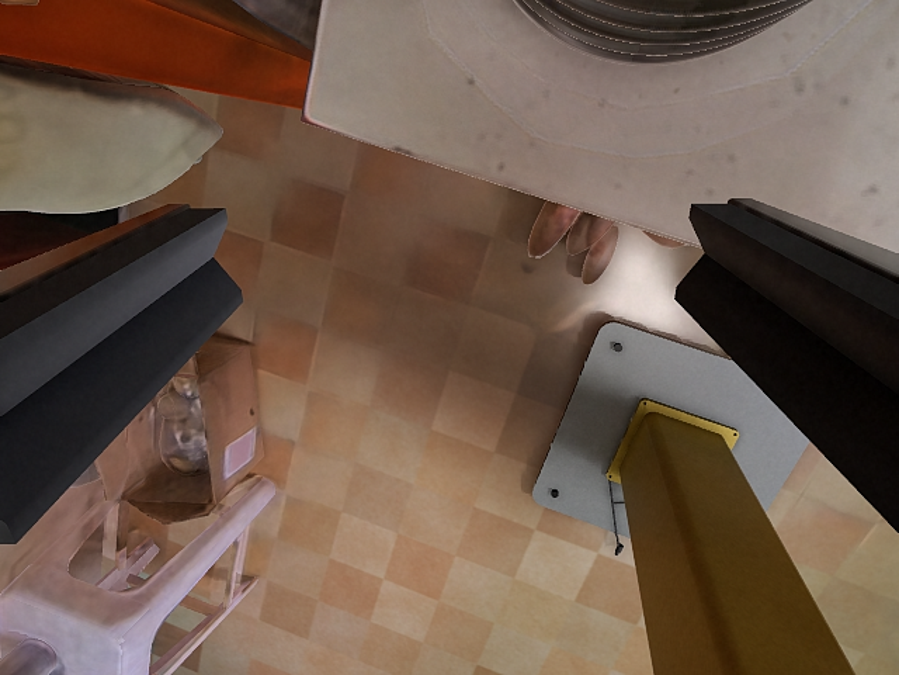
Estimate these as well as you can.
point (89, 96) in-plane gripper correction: left: 16.4 cm; up: 2.4 cm
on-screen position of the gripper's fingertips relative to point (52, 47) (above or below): below
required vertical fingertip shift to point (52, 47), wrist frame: up: 4.3 cm
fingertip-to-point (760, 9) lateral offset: right: 8.7 cm
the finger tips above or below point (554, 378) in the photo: above
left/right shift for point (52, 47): left: 16.3 cm
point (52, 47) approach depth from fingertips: 11.8 cm
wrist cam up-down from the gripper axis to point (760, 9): up: 5.0 cm
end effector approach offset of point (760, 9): 5.7 cm
